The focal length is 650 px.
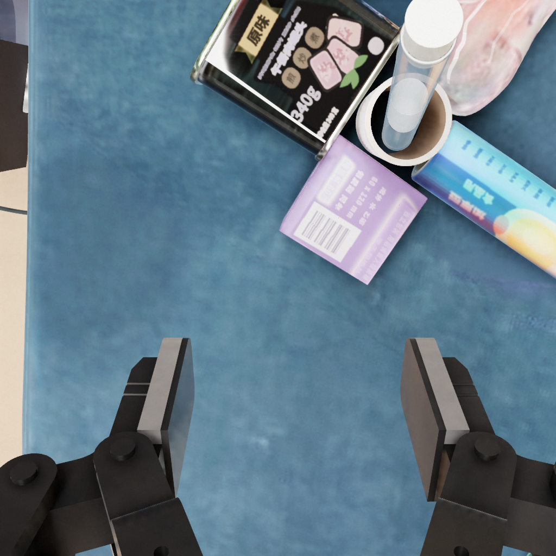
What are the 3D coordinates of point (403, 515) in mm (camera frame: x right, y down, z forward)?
(97, 184, 504)

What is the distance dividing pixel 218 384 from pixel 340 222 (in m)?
0.163

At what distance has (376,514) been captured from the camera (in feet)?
1.658

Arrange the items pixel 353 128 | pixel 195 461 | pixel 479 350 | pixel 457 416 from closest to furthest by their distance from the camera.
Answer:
pixel 457 416 → pixel 353 128 → pixel 479 350 → pixel 195 461

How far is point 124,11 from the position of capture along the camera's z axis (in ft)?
1.392

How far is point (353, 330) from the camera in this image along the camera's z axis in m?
0.469

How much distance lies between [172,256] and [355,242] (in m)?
0.136

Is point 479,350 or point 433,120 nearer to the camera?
point 433,120

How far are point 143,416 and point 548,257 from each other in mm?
334

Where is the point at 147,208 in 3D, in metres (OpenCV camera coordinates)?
(-0.091, -0.049, 0.456)

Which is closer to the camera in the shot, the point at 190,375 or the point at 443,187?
the point at 190,375

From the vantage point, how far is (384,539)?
1.675 feet

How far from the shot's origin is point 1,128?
2.316ft

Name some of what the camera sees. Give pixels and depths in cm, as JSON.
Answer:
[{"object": "white holder", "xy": [425, 138], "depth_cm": 38.5}, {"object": "clear tube", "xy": [409, 104], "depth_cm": 30.1}, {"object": "purple box", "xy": [371, 199], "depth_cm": 40.1}, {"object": "black luncheon meat can", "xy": [315, 57], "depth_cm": 37.8}]

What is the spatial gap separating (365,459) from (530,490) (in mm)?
377

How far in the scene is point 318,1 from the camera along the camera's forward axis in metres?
0.370

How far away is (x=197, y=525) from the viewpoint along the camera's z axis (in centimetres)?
51.7

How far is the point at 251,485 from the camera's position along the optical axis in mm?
506
